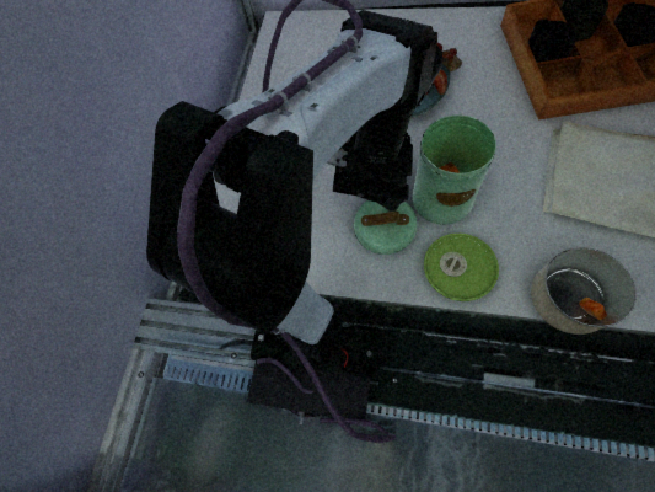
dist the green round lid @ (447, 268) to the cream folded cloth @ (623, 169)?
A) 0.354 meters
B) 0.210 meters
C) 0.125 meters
A
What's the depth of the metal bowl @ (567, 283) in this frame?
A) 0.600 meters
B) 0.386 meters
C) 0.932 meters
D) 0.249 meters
A
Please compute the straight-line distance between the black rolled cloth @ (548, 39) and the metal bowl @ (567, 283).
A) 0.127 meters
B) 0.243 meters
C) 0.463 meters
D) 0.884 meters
C
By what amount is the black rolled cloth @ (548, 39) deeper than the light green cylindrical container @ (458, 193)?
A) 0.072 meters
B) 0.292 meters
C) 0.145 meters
C
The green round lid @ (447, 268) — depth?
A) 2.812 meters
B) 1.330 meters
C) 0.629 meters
C
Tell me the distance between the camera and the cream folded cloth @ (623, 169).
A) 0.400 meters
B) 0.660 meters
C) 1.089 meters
B
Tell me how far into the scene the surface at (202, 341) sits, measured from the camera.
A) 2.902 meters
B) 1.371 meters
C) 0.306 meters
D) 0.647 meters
D
